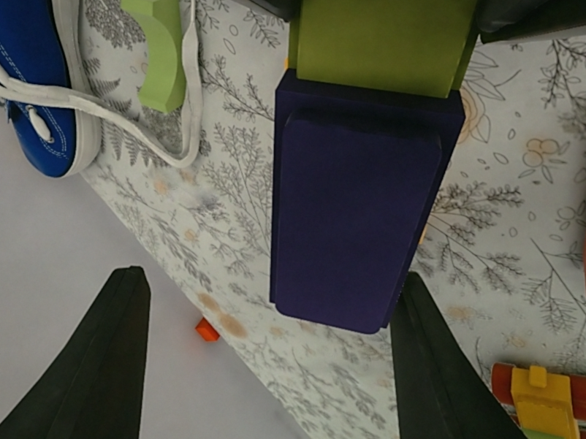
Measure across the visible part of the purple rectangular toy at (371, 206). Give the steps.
Physical span ~ 3.2 cm
Edge pixels: (271, 193), (429, 214)
Apparent span = sqrt((429 - 271)**2 + (214 - 193)**2) = 159 px
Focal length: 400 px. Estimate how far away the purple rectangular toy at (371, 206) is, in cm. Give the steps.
Distance = focal length * physical span / apparent span = 400 * 3.2 / 159 = 8.1 cm
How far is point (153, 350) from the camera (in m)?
0.47
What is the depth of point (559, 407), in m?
0.25
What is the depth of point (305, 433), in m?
0.58
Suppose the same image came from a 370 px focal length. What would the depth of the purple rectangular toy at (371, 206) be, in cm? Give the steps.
Distance = focal length * physical span / apparent span = 370 * 3.2 / 159 = 7.4 cm
